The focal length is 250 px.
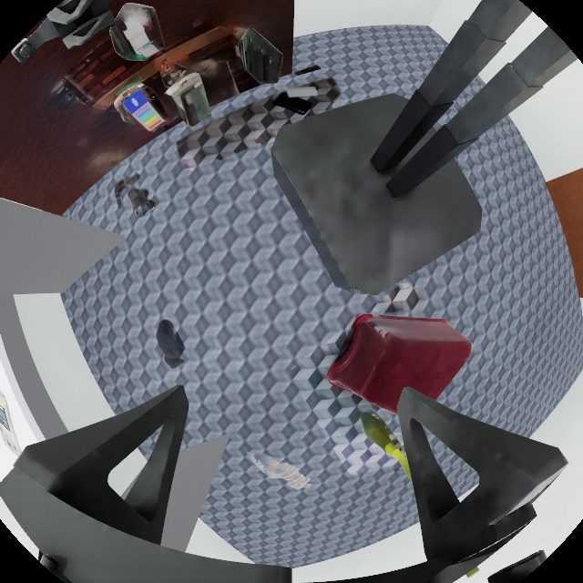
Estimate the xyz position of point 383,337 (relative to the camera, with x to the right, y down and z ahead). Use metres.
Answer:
(0.275, 0.138, 0.723)

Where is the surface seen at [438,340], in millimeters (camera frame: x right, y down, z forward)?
(434, 144, 656)

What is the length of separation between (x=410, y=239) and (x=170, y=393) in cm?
77.3

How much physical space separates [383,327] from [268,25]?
3.898 feet

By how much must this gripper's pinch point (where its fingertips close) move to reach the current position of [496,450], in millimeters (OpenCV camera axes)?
(54, -6, -62)

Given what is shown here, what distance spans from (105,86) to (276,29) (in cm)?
66.5

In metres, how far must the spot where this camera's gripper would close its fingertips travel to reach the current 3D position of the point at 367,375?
0.674

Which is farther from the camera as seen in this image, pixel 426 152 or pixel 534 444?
pixel 426 152

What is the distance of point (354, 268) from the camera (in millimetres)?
711

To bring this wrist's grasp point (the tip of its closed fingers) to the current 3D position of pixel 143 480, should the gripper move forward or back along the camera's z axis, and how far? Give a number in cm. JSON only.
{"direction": "back", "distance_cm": 3.5}

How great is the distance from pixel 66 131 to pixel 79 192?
0.420 m

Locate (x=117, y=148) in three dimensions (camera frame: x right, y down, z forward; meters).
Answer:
(-0.778, -0.636, 0.824)

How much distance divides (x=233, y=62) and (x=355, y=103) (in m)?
0.510

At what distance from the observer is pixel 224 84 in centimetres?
79.9

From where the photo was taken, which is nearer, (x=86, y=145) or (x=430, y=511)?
(x=430, y=511)

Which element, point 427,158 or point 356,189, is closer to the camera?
point 427,158

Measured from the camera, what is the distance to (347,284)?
0.715 meters

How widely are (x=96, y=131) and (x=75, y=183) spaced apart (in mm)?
320

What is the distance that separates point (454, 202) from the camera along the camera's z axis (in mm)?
711

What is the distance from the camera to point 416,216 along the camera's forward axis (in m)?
0.710

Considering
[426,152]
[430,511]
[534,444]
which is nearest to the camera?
[534,444]

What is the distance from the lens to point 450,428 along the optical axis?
64 millimetres

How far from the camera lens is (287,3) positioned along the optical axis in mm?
486

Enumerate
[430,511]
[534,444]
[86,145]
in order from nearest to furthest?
[534,444], [430,511], [86,145]

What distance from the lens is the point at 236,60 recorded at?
2.264 feet

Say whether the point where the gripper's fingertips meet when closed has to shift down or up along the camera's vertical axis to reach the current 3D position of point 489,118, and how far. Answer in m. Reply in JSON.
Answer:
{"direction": "up", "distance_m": 0.331}

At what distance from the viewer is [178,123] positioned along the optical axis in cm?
91.1
